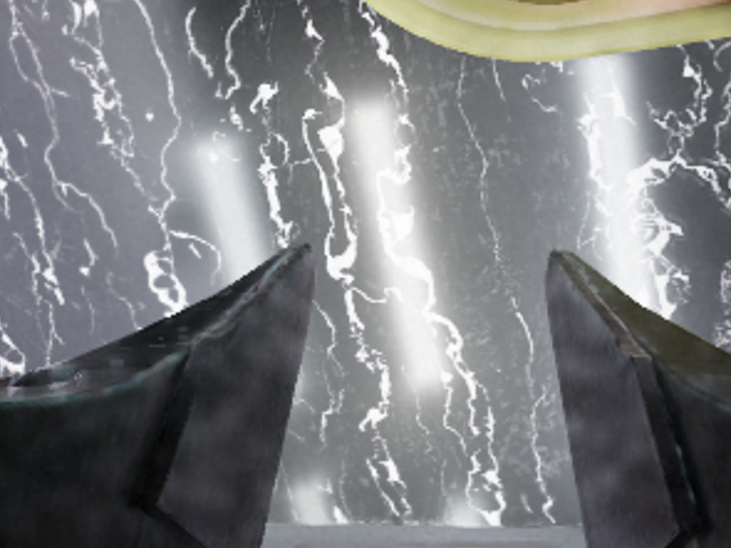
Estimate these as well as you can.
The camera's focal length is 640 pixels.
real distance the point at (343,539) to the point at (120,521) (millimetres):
440
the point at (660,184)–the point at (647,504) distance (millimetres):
263
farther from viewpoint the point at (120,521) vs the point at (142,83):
point at (142,83)
